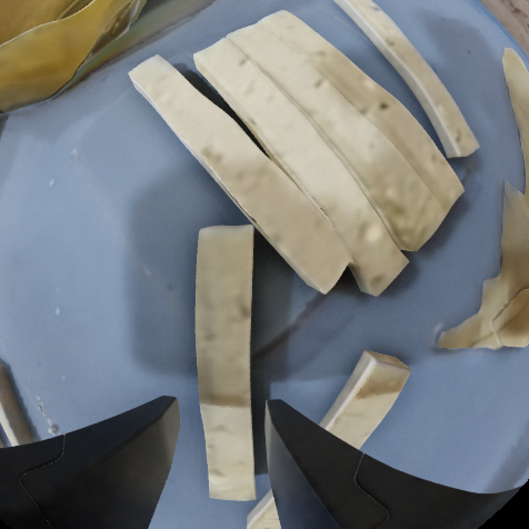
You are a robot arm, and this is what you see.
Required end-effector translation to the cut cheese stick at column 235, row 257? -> 0.1 in right / 1.7 in up / 0.3 in forward.
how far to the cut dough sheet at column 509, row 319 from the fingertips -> About 5.3 in.
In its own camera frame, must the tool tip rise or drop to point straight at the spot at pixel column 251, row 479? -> Down.
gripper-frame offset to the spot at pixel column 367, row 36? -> 2.6 in right / 5.8 in up / 0.6 in forward.
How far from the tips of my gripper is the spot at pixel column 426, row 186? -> About 3.8 in.
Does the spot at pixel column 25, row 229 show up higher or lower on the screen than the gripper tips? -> Higher.
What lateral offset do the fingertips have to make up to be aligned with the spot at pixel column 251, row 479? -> 0.3 in right.
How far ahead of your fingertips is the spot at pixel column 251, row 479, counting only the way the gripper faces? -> About 0.3 in.
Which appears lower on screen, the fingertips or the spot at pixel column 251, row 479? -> The spot at pixel column 251, row 479.
